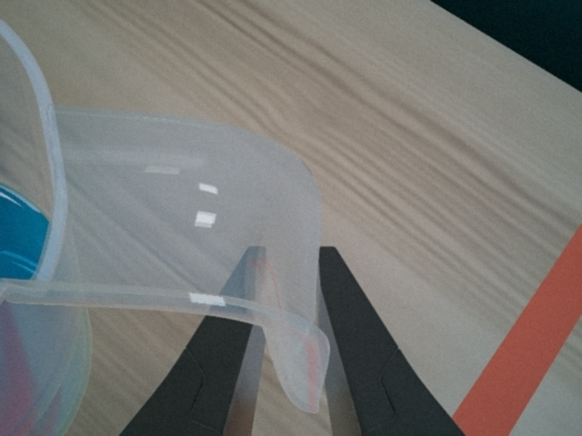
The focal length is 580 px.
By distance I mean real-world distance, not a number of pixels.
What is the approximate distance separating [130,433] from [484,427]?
0.166 meters

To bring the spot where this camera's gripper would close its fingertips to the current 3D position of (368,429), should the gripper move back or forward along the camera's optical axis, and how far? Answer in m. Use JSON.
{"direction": "back", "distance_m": 0.047}

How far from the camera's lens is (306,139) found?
27.2 centimetres

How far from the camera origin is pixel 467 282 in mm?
244

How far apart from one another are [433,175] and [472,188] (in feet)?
0.062

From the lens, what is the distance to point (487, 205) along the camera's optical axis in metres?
0.264

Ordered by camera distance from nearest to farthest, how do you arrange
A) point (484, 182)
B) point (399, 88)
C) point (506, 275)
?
1. point (506, 275)
2. point (484, 182)
3. point (399, 88)

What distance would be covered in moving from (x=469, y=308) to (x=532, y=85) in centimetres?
13.9

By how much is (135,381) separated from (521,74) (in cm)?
24.7

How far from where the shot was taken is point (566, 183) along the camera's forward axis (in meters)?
0.275

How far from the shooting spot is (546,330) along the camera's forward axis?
9.30 inches

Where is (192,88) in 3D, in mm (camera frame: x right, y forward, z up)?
(-48, 281, 63)

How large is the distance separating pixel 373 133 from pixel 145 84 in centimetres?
11.3

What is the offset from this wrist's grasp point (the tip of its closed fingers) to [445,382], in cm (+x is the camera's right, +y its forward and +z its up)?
(6.0, 8.6, -5.3)

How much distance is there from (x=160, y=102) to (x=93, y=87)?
33 millimetres

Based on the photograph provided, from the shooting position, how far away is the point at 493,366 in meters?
0.226

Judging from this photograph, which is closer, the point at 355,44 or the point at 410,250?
the point at 410,250

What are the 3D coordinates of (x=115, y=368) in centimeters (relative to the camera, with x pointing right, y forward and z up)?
(-6.4, 21.1, -5.5)

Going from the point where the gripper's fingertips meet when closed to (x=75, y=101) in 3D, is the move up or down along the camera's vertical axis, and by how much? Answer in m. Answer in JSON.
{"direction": "up", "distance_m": 0.065}

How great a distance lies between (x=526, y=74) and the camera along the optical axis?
310mm

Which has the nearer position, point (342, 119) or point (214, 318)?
point (214, 318)

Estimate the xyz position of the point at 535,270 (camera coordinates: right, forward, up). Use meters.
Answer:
(0.106, 0.250, -0.023)

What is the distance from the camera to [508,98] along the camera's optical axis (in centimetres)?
30.0

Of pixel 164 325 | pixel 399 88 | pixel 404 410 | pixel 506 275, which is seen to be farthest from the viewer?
pixel 399 88

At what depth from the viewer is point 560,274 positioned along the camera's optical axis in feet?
0.820

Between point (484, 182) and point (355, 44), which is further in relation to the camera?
point (355, 44)

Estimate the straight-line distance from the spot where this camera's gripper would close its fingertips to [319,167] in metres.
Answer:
0.135
